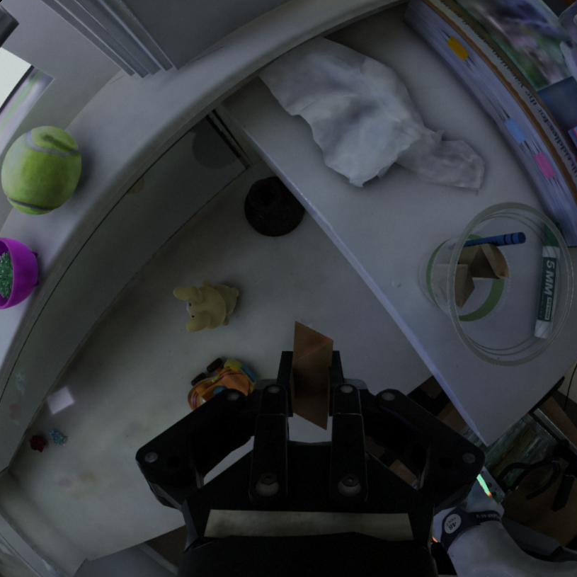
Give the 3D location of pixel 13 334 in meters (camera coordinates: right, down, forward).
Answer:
(-0.270, 0.037, 0.210)

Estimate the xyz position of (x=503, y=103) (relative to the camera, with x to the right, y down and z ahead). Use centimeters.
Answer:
(18.7, -17.3, 18.9)

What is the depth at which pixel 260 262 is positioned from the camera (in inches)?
18.51

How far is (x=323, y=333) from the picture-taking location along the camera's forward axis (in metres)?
0.470

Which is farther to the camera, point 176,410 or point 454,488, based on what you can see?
point 176,410

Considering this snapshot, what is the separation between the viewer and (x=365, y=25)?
0.735 feet

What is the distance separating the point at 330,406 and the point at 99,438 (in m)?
0.663

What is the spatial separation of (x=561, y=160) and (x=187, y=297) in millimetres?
424

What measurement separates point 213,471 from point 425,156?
0.618 meters

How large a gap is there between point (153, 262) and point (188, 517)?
0.474m

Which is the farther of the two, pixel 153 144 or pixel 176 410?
pixel 176 410

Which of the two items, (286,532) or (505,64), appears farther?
(505,64)

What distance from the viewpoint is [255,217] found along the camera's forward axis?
454mm

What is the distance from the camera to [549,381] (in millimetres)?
236

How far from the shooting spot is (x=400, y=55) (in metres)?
0.225

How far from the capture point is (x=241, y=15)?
0.514 feet

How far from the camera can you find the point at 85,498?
1.888 ft
